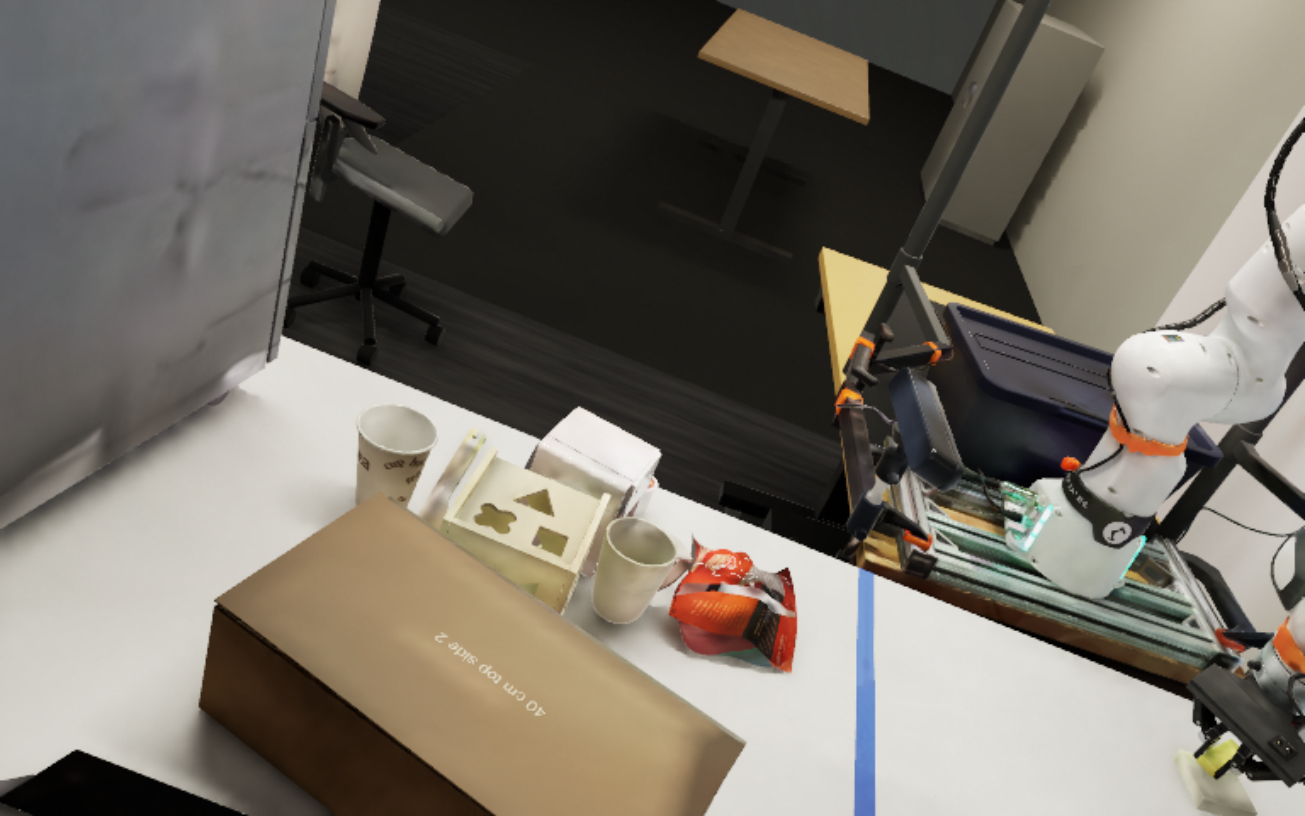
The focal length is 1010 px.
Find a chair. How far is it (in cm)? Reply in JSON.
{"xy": [442, 221], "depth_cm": 253.4}
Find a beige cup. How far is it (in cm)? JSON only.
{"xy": [632, 553], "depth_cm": 116.4}
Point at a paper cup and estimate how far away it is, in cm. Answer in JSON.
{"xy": [395, 446], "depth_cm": 117.6}
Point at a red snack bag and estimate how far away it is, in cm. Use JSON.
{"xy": [712, 602], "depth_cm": 114.5}
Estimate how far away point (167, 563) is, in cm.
99.9
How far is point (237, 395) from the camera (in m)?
1.253
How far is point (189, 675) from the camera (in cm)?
90.3
